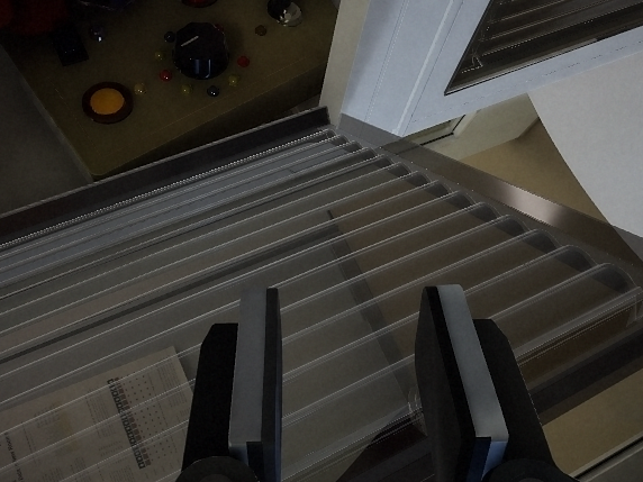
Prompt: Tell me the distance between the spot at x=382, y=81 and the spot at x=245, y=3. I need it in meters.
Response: 0.095

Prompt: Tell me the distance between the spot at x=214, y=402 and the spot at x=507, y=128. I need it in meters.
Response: 1.673

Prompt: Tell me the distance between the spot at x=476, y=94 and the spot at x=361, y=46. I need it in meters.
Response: 0.110

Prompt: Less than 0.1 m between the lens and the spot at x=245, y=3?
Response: no

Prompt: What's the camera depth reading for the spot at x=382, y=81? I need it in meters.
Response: 0.273

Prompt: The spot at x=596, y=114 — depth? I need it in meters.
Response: 0.563

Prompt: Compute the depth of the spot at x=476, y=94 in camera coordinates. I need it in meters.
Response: 0.331

